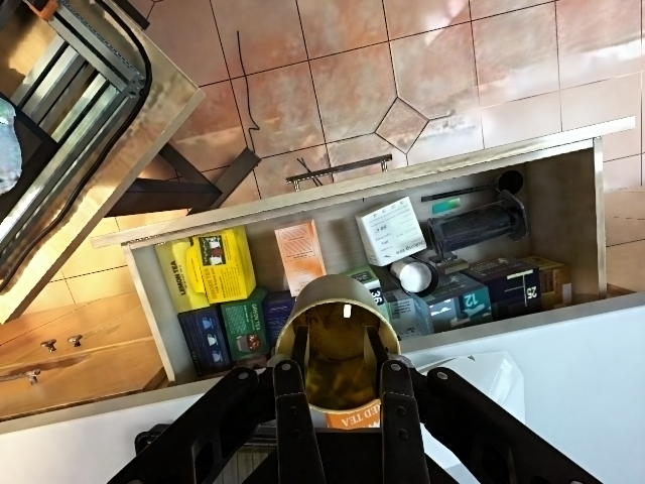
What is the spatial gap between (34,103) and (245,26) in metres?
1.009

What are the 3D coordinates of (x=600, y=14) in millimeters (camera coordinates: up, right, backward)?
(981, 1199, -1113)

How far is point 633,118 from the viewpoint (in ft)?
1.160

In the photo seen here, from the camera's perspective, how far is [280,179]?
4.052ft

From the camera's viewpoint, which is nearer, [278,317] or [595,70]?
[278,317]

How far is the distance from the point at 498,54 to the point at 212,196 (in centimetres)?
138.8

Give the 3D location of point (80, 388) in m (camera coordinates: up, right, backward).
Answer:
(-0.271, -0.448, -0.477)

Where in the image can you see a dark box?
(508, 284)

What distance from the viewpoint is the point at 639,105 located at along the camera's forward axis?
1177mm

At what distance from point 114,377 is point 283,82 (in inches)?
47.42

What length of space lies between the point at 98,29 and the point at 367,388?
2.182ft

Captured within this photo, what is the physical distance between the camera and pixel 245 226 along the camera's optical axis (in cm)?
53.8

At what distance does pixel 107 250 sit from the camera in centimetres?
129.5

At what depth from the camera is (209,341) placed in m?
0.502

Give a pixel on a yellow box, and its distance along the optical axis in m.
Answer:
[218, 272], 0.477 m

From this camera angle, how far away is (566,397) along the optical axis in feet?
1.231

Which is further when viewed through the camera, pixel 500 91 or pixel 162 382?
pixel 500 91

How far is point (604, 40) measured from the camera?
1.131m

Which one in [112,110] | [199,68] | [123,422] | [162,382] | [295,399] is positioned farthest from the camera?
[199,68]
